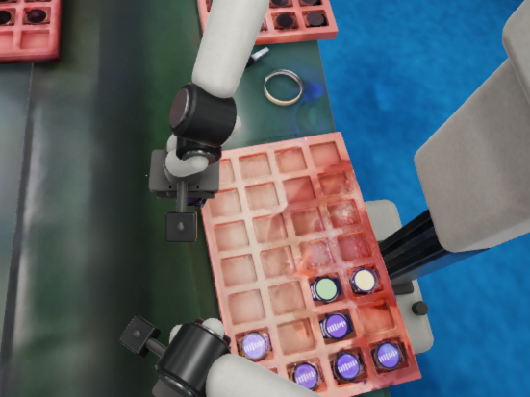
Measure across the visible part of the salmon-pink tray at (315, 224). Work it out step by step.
True size ≈ 29.7 cm
Edges: (217, 298), (378, 246)
Size in pixels = √((378 − 217)² + (298 − 246)²) = 169 px
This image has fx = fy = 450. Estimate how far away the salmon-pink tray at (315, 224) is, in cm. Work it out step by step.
Depth = focal length × true size ÷ size in pixels = 450 × 29.7 ÷ 169 = 79.1 cm
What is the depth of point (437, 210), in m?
0.651
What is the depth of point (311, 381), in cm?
69.3
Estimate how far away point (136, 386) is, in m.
0.697
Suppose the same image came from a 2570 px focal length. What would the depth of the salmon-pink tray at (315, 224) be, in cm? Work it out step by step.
Depth = focal length × true size ÷ size in pixels = 2570 × 29.7 ÷ 169 = 451.7 cm
